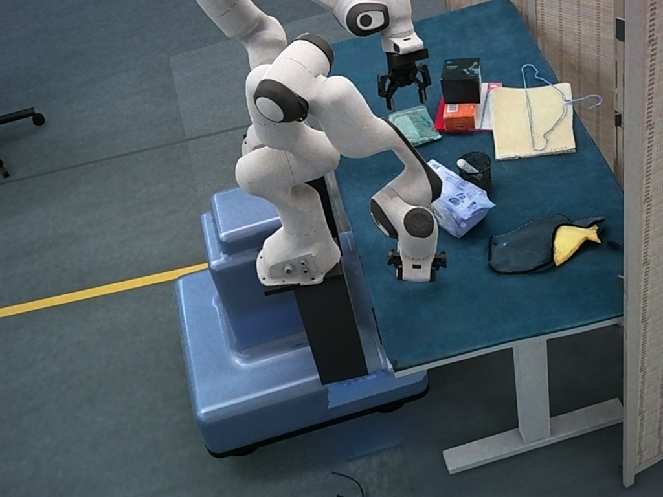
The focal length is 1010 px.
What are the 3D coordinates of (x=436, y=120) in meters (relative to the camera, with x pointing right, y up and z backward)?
(0.308, 0.377, -2.965)

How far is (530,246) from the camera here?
2.56 meters

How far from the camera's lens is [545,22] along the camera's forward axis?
10.762 ft

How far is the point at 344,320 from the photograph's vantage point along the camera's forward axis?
9.002 ft

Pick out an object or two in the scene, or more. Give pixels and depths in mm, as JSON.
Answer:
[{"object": "black box", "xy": [468, 81], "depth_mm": 2855}, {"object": "orange box", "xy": [456, 121], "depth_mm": 2889}]

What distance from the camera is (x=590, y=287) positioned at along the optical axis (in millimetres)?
2441

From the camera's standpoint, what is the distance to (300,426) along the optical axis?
3045 mm

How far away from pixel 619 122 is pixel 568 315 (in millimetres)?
601

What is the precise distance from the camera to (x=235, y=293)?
2.87 metres

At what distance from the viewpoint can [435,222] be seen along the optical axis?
2.24 m

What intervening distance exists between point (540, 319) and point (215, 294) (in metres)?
1.23

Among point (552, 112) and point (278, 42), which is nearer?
point (278, 42)

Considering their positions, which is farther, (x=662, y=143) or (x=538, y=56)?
(x=538, y=56)

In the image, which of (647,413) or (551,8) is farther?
(551,8)

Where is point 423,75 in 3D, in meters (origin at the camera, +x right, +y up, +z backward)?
(0.246, 0.466, -2.705)

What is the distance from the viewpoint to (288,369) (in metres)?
3.00

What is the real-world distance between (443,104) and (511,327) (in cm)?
87.9

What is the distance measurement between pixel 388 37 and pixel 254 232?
638 millimetres
